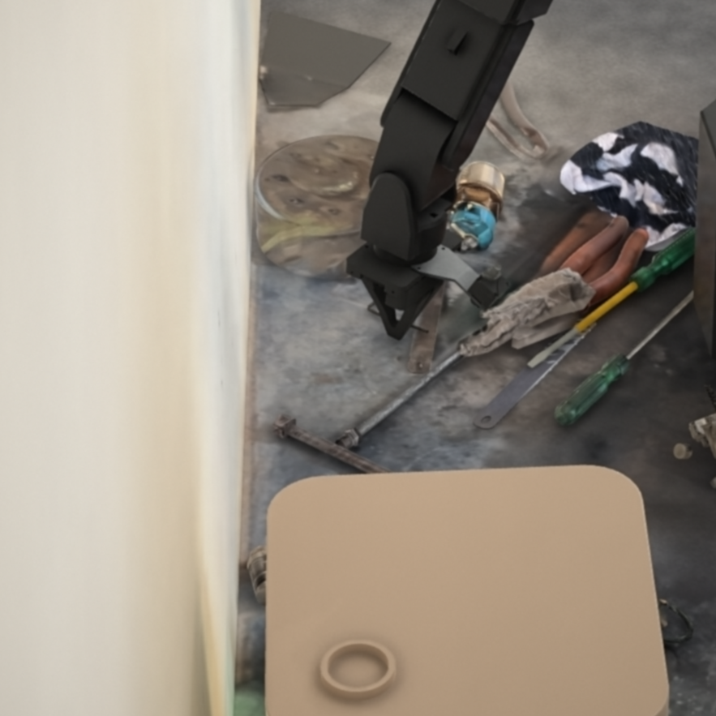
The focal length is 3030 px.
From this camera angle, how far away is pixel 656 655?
1.956m

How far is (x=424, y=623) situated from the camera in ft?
6.522

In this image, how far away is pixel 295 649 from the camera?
1.973 metres

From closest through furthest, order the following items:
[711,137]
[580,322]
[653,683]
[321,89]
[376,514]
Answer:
[653,683], [376,514], [711,137], [580,322], [321,89]

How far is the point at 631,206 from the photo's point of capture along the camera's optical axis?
292.9 centimetres

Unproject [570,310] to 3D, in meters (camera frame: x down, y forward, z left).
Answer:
(-0.044, 2.783, -0.195)

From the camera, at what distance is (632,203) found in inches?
115.45

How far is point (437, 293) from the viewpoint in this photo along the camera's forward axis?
9.385ft

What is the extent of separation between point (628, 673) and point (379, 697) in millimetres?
161

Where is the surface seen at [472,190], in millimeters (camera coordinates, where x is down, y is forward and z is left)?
(-161, 2914, -110)

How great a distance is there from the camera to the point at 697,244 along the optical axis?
2.721 metres

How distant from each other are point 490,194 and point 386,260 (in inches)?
8.88

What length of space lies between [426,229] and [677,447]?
0.298 m

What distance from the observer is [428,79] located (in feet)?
8.606

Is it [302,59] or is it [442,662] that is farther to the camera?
[302,59]

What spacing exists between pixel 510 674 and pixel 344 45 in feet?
4.491

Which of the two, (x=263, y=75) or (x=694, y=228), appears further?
(x=263, y=75)
